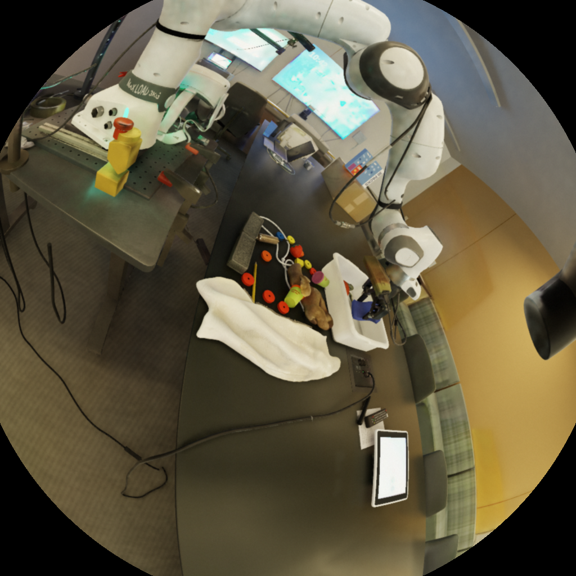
Q: I need to know which is nearer the camera, the black cable at (197, 441) or the tablet at (383, 473).
A: black cable
Q: Work out how far the point at (211, 427) is from the camera's viewpoint. Use cm.
A: 31.7
Q: What distance separates the point at (378, 62) from the camera? Use cm.
A: 16.0
Q: i need the depth for the whiteboard eraser at (242, 256)
Use cm.
A: 55.6
Q: What's the spatial distance between the chair at (415, 356) and the virtual reality headset at (210, 82)? Use cm.
A: 155.1
Q: Please tell me the depth of the cream cloth at (225, 300) as seen from the camera. Use cm.
A: 42.2
Q: What's the camera's distance to the chair at (415, 356)? Use cm.
A: 113.2
Q: How far do you reckon the cream cloth at (225, 300) is from the tablet at (383, 473)? Use cm.
A: 70.4
